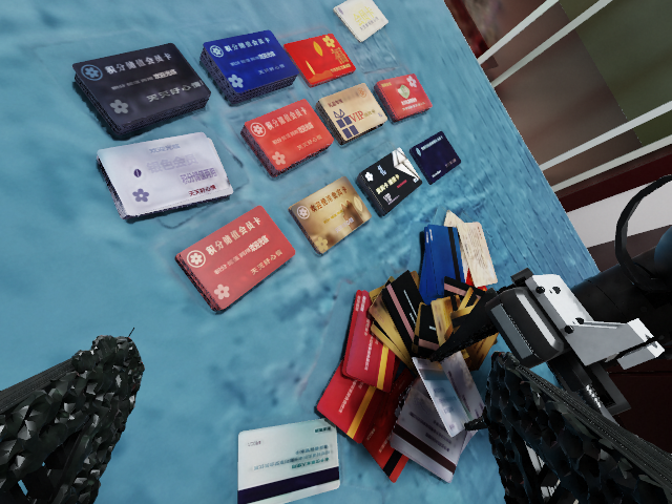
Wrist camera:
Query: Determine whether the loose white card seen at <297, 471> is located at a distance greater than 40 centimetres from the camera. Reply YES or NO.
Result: NO
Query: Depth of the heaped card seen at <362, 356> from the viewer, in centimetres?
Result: 34.0 centimetres
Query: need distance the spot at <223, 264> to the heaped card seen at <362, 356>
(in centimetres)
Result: 15.1 centimetres
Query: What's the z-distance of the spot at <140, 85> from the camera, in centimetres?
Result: 29.6 centimetres
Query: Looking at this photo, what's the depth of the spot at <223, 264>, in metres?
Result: 0.296 metres
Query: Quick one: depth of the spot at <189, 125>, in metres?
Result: 0.328 metres
